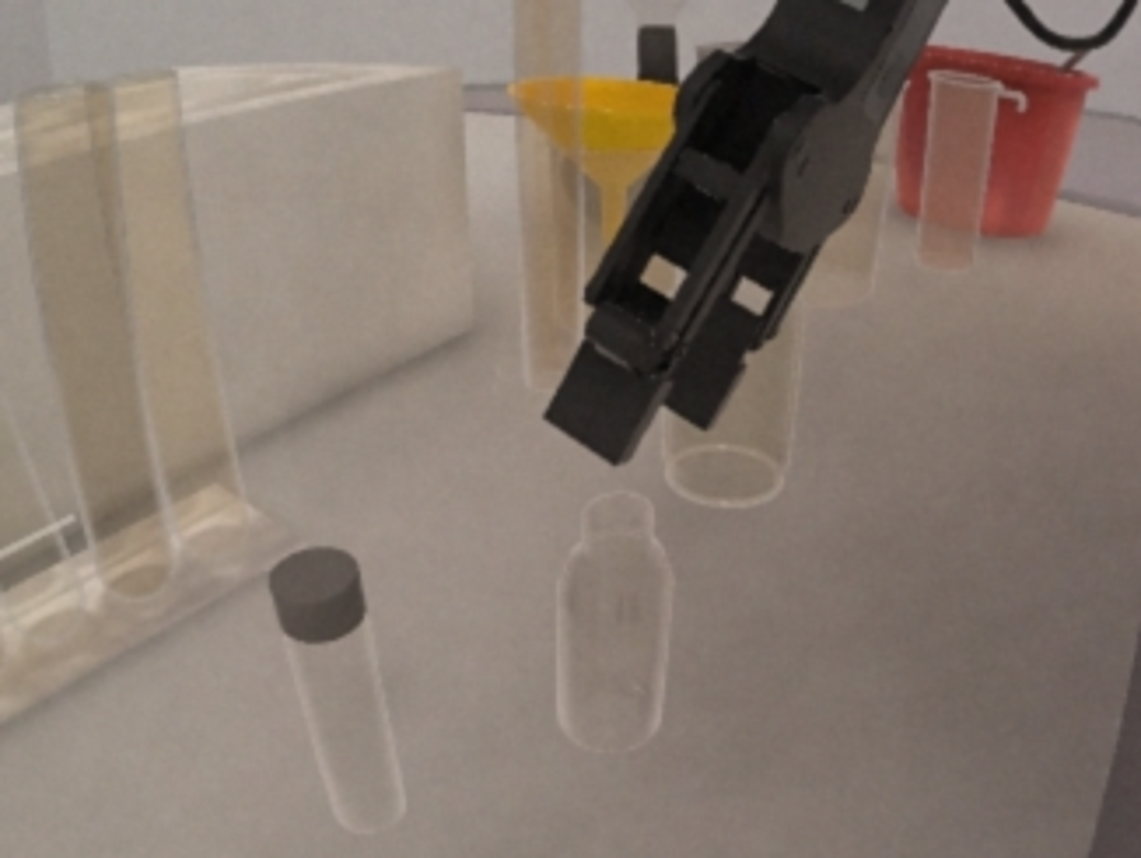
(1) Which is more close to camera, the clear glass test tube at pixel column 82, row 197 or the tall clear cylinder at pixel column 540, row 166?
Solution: The clear glass test tube is nearer the lens.
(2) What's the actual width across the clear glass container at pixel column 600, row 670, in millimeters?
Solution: It measures about 30 mm.
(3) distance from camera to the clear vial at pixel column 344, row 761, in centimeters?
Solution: The depth is 20.8 cm.
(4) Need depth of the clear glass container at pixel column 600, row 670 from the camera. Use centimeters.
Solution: I'd say 23.6 cm.
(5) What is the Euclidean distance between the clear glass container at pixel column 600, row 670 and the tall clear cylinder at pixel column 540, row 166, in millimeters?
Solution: Looks like 246 mm.
